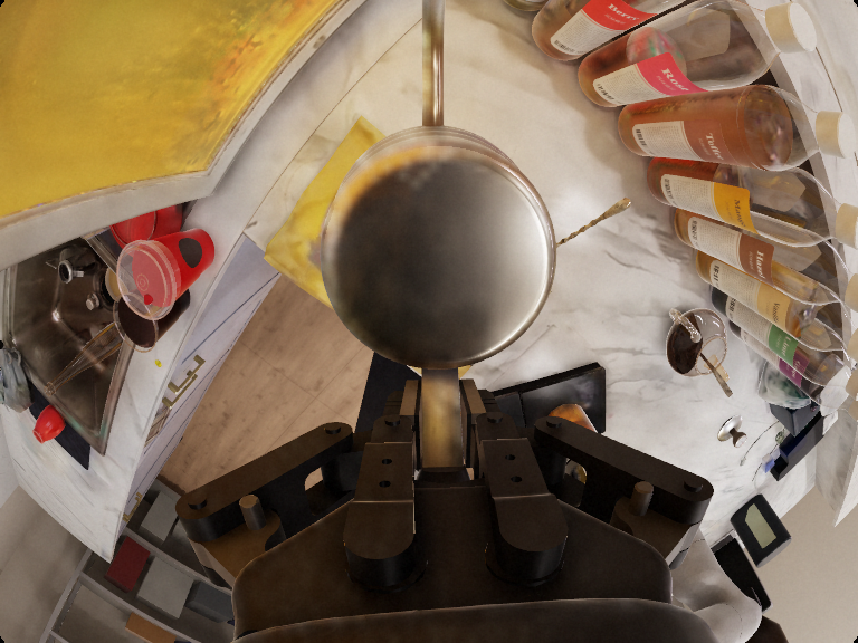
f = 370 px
Move the jaws to point at the rose syrup bottle at (724, 61): how far each way? No need to be exact.
=> 0.18 m right, 0.20 m up
Which one, up or down in the camera frame, makes the tool point straight at the red drink cup at (180, 248)?
=> up
How far sideways must you move the gripper to be aligned with the red drink cup at (180, 248)? No need to be exact.
=> 0.28 m left
How far does the red drink cup at (180, 248) lie from the point of view of this shot? No need to be exact.
=> 0.34 m
how far is the rose syrup bottle at (724, 61) in front of gripper along the direction its pointing
No need to be exact.
=> 0.03 m
